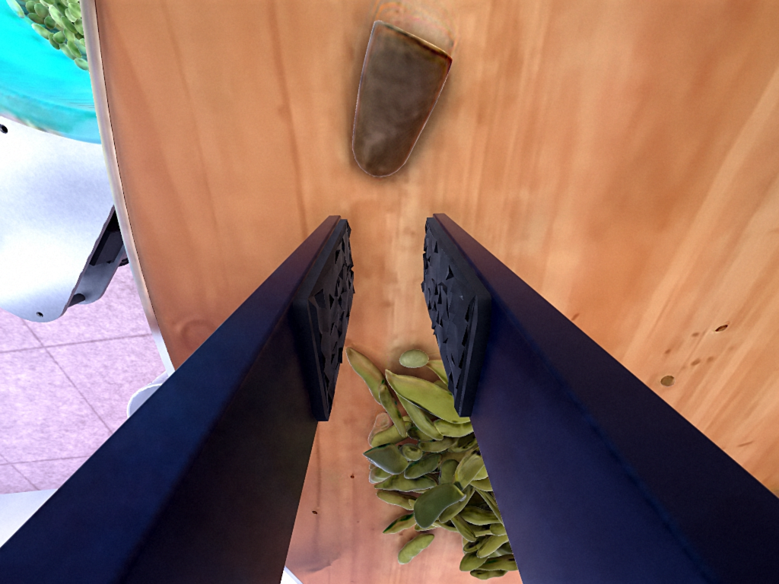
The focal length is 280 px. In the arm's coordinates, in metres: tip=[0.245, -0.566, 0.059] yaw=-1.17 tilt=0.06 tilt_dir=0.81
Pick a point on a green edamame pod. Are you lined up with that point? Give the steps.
Green edamame pod: pixel (408, 551)
Spot straight below the gripper: (388, 237)
Offset right in the picture ≈ 0.010 m
Offset up in the picture ≈ -0.231 m
Picture right, in the arm's axes = (cos(yaw), sin(yaw)) = (cos(-1.17), sin(-1.17)) = (0.390, -0.921)
Picture up, in the arm's axes = (-sin(yaw), cos(yaw)) = (0.921, 0.390)
Move = offset right × picture right + offset up × picture up = 0.010 × (0.390, -0.921) + (-0.231) × (0.921, 0.390) = (-0.209, -0.099) m
Target = tip + move = (0.245, -0.566) + (-0.209, -0.099) = (0.036, -0.665) m
Length of the move = √((-0.209)² + (-0.099)²) = 0.231 m
Lined up (within 0.02 m)? 0.231 ≥ 0.02, so no
